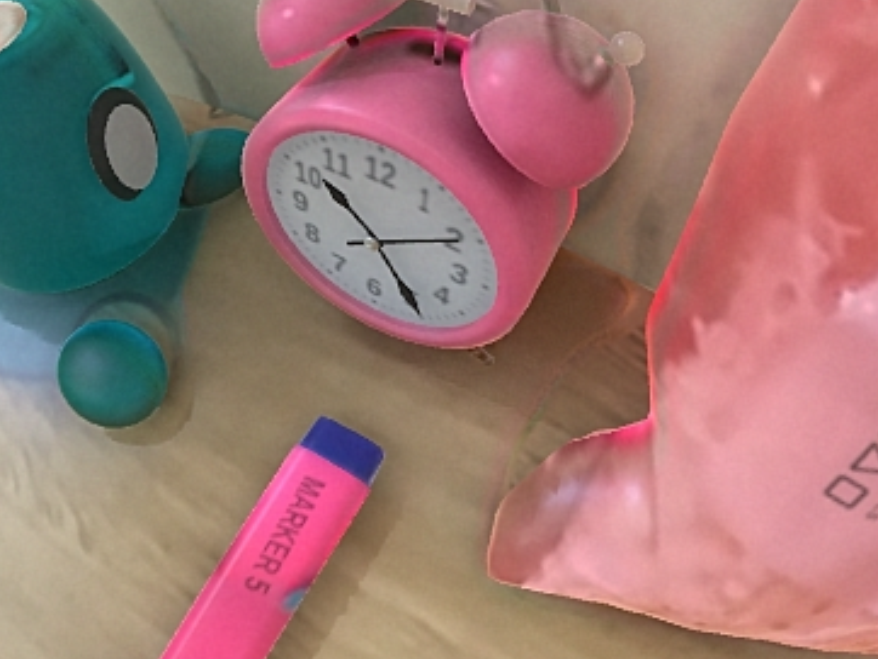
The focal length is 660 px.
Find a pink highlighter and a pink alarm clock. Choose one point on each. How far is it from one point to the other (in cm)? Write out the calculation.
Pink highlighter: pixel (251, 614), depth ≈ 17.3 cm
Pink alarm clock: pixel (338, 180), depth ≈ 15.4 cm
Offset across the image ≈ 11.5 cm
Depth offset = 17.3 - 15.4 = 1.9 cm
Total distance = √(offset across the image² + depth offset²) = √(11.5² + 1.9²) = 11.7 cm
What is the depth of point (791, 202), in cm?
9.8
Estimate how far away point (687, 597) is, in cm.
14.6
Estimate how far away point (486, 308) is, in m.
0.166
